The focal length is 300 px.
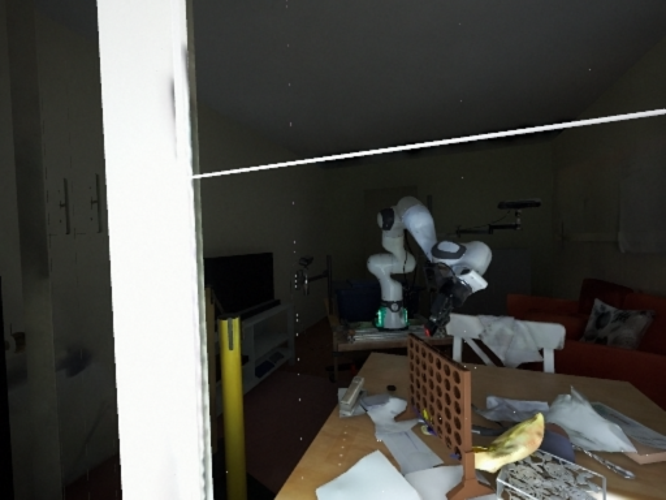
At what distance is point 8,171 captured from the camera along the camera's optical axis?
54.25 inches

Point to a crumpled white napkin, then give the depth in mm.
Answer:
(595,427), 732 mm

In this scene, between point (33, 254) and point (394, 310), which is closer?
point (33, 254)

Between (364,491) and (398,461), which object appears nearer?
(364,491)

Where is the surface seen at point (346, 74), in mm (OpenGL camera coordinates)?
(98, 1257, -2132)

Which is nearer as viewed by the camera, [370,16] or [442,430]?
[442,430]

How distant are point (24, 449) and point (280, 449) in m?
1.239

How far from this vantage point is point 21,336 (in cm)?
73.4

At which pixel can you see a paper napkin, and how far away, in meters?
(493, 406), 0.870 meters

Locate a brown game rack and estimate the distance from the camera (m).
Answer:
(454,399), 0.617 m

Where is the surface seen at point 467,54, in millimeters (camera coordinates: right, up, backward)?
(877, 1275, -1931)

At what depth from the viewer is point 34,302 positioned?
2.060ft

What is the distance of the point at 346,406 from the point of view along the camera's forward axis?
2.847 ft

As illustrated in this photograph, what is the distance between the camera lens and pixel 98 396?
1.712 metres

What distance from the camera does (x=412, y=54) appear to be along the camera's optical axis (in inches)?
75.36

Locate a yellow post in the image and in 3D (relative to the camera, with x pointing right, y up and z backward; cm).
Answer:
[232,426], at (-32.3, -56.5, -95.1)

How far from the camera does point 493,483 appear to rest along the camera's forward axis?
2.020 feet

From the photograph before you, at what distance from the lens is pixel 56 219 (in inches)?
60.80

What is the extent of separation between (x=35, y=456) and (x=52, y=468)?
0.171 ft

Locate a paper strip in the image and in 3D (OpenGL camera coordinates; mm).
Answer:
[414, 449], at (197, -483, -718)

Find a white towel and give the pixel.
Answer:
(500, 340)

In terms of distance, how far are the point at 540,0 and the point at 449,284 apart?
5.449 feet

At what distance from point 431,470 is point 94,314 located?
190.8cm
